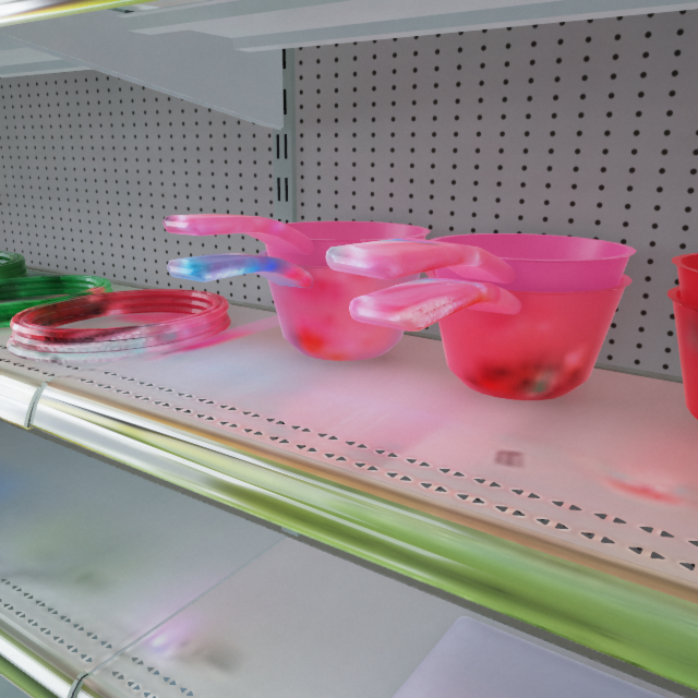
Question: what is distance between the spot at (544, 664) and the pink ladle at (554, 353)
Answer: around 14.1 in

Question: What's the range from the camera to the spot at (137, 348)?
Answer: around 27.6 in

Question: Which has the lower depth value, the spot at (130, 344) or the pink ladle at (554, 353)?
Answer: the pink ladle at (554, 353)

